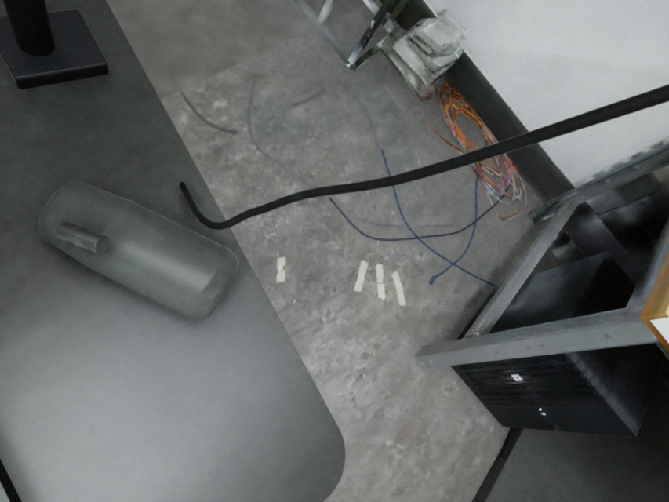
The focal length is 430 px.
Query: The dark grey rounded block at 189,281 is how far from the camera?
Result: Maybe 10.4 inches.
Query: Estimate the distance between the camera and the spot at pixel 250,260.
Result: 48.4 inches from the camera.
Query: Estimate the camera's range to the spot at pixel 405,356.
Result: The camera is 52.5 inches from the spot at pixel 405,356.
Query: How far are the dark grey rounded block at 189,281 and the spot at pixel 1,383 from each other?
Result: Best guess: 4.7 inches.
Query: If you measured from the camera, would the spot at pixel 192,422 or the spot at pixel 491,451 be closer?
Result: I'd say the spot at pixel 192,422.
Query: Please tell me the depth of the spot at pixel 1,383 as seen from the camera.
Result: It's roughly 10.0 inches from the lens.
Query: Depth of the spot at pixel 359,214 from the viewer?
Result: The depth is 56.1 inches.
